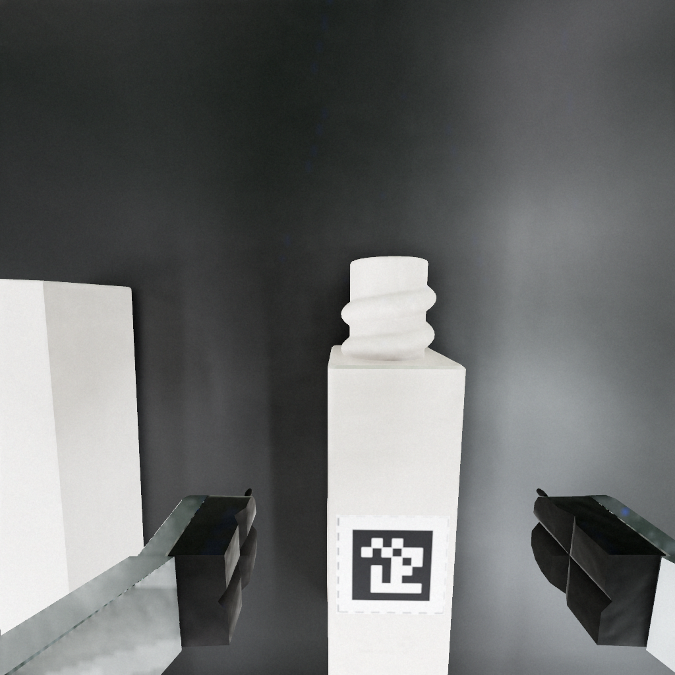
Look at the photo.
Pointing the fingers straight at pixel (457, 588) calls for a shift of 3 centimeters right and 6 centimeters down.
Counting only the direction the gripper points, pixel (457, 588) is ahead of the jaw tips by 3 centimeters.
The gripper, to aim squarely at pixel (565, 134), must move in the image up.
